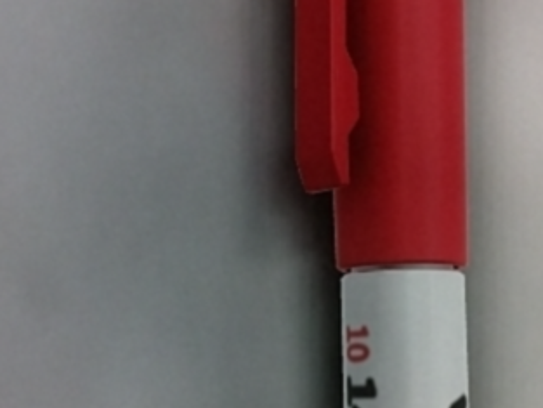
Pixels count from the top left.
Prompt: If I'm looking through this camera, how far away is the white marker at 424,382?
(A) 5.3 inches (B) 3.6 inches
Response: (B) 3.6 inches

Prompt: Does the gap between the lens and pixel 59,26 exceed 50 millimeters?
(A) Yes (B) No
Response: (A) Yes

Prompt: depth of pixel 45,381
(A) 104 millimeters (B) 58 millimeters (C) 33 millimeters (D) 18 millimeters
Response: (A) 104 millimeters

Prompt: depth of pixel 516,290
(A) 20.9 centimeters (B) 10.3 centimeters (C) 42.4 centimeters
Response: (B) 10.3 centimeters

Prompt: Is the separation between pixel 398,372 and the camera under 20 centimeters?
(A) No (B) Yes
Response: (B) Yes

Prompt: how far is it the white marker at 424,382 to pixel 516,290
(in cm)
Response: 1.6 centimeters

